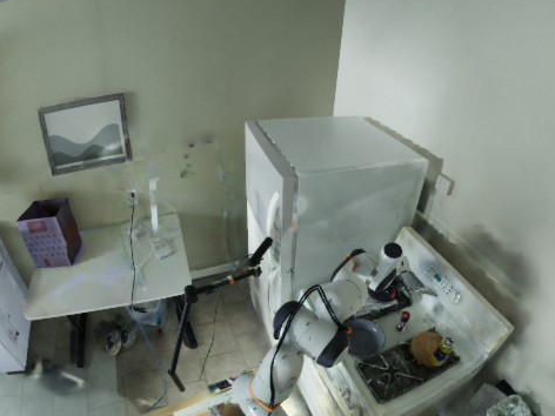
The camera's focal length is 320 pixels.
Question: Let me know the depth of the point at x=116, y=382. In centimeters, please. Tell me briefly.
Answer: Estimated at 186 cm.

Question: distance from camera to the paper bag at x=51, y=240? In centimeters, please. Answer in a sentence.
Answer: The paper bag at x=51, y=240 sits about 169 cm away.

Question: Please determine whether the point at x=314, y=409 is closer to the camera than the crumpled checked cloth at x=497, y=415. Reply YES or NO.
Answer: NO.

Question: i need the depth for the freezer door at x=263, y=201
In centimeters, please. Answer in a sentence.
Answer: The camera is 152 cm from the freezer door at x=263, y=201.

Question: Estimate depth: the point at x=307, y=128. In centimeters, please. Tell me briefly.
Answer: Looks like 168 cm.

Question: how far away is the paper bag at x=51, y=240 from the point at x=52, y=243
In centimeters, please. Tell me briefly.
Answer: Estimated: 3 cm.

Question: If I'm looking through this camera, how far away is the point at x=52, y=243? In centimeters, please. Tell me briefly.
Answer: Roughly 171 cm.

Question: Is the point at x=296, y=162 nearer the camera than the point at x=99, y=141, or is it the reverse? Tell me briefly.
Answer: The point at x=296, y=162, I think.

